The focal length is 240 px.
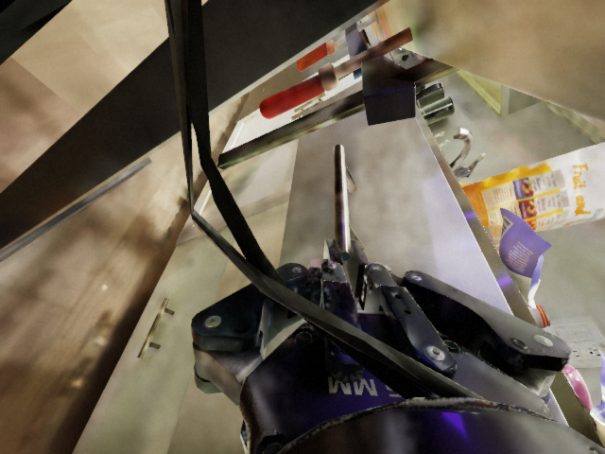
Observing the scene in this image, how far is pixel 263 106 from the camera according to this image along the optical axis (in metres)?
0.250

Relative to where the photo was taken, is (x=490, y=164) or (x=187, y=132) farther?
(x=490, y=164)

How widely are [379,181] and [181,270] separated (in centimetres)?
64.8

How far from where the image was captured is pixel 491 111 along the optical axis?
129.0 cm

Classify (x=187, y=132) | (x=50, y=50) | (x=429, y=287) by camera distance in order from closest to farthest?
(x=187, y=132) < (x=429, y=287) < (x=50, y=50)

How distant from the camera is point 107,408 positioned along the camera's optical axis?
0.508m

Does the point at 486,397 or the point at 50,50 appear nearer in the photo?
the point at 486,397

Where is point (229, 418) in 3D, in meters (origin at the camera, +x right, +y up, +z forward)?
(-0.107, -0.278, 0.353)

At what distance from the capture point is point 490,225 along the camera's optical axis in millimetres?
504

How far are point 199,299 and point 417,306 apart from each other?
57.3cm

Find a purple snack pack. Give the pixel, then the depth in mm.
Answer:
[516, 234], 275 mm

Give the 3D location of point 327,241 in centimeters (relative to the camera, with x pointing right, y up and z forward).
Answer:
(1.7, -1.0, 16.1)

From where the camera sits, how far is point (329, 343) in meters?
0.071

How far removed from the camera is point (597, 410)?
0.614ft

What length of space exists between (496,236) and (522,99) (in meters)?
1.084

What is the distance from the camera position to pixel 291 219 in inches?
10.49

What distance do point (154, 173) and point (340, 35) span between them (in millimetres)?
1258

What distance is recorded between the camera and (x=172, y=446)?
37.2cm
